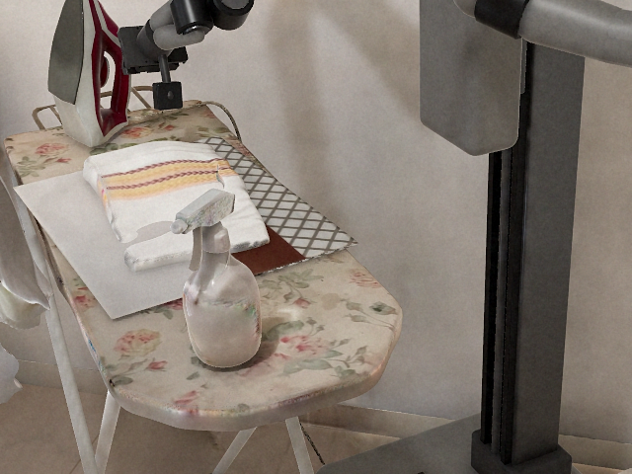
sensor-to-spray bottle at (226,311) distance - 1.2 m
the ironing board at (303,346) z-depth - 1.3 m
the spot at pixel (297,372) z distance from camera - 1.2 m
depth at the spot at pixel (228,257) - 1.2 m
depth at the spot at pixel (136,58) - 1.7 m
proximity winner the spot at pixel (95,132) vs the spot at pixel (594,19) - the spot at pixel (594,19)
